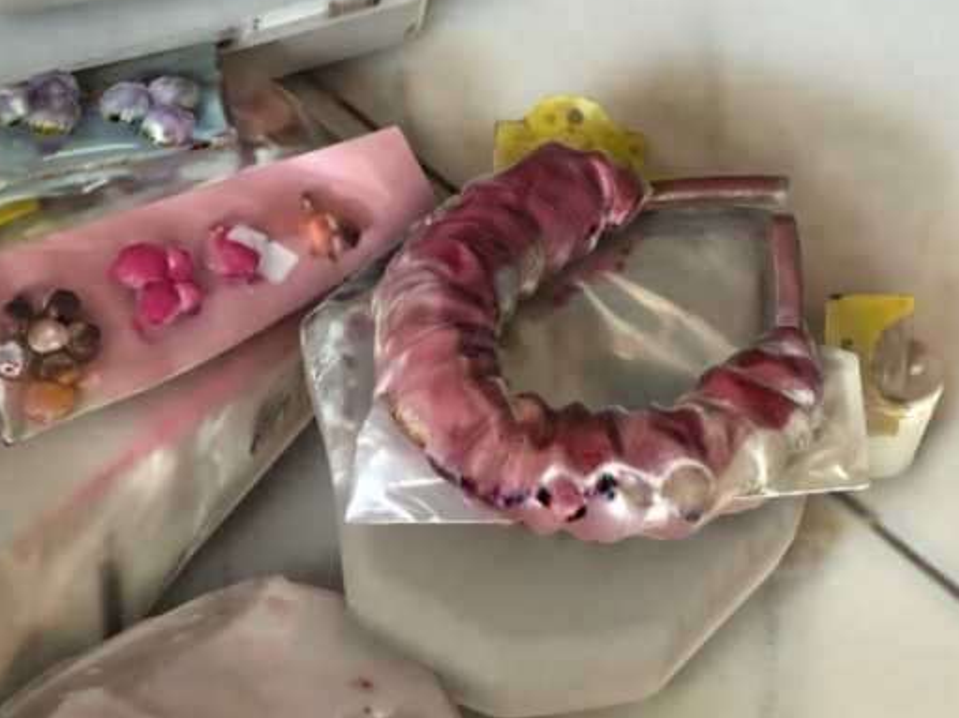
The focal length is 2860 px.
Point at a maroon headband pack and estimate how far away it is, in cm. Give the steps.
Position in the image: (586, 531)
Edges: (401, 236), (760, 584)
Span in pixels = sqrt((760 - 401)^2 + (584 - 236)^2) = 500 px
Real span ≈ 15.0 cm
Depth = focal length * real span / span in pixels = 2860 * 15.0 / 500 = 85.8 cm
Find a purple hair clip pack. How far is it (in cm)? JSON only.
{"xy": [83, 104], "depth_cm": 90.3}
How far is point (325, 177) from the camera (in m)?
0.907
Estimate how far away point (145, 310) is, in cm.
85.5
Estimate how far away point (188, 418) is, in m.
0.876
